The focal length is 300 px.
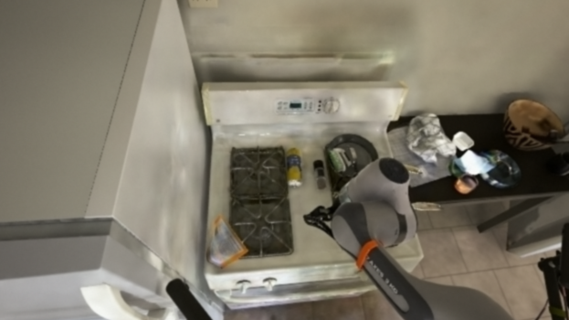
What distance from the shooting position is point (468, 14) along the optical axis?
1.114 meters

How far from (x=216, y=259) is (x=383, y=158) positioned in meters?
0.640

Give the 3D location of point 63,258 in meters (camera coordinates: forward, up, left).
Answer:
(0.421, -0.131, 0.294)

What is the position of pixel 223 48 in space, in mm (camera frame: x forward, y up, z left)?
(1157, 423, 231)

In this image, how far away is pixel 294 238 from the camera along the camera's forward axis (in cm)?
108.5

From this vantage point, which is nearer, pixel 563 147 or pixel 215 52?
pixel 215 52

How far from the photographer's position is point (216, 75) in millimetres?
1269

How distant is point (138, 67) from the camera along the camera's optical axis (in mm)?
608

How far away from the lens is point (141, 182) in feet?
1.847

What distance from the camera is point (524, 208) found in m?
1.707

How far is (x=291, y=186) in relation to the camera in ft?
3.861

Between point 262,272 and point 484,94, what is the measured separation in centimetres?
143.6

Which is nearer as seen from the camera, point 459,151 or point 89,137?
point 89,137

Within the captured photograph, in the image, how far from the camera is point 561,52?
52.40 inches

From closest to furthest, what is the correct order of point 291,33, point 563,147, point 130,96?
point 130,96, point 291,33, point 563,147

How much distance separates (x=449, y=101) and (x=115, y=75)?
1.559m

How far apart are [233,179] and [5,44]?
2.435 ft
